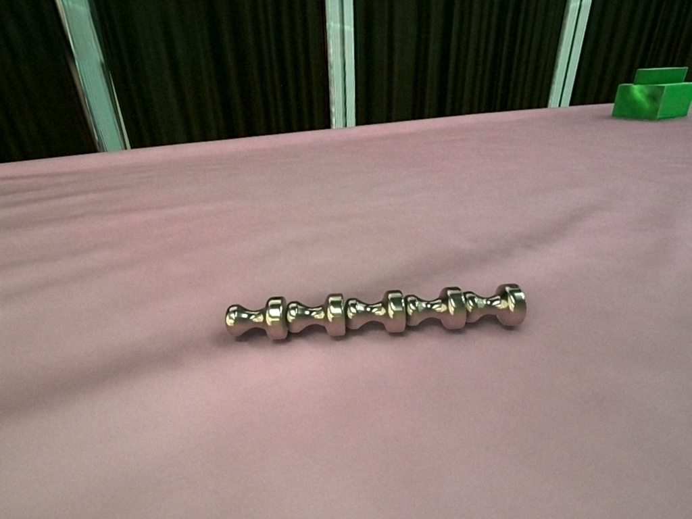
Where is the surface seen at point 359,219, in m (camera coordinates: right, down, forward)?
(0.007, -0.020, 0.187)

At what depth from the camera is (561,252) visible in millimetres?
146

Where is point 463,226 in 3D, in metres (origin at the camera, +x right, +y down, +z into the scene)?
(0.054, -0.015, 0.174)

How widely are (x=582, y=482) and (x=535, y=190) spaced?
185 mm

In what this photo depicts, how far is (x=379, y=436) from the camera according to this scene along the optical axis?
0.076 metres

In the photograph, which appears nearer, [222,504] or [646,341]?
[222,504]

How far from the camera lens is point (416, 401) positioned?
84 millimetres

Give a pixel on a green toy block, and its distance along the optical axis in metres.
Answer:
(636, 101), 0.450 metres

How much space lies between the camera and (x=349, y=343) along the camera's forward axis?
4.02 inches

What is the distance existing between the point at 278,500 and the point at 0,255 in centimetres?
17.6

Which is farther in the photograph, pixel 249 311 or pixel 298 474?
pixel 249 311

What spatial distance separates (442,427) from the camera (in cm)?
7.7

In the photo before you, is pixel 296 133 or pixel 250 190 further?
pixel 296 133

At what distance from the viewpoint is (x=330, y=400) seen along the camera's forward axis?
0.085 metres

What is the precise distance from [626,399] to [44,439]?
12.3cm

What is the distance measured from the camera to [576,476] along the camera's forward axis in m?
0.067

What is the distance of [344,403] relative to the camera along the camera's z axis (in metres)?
0.084

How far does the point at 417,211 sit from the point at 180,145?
0.276 meters
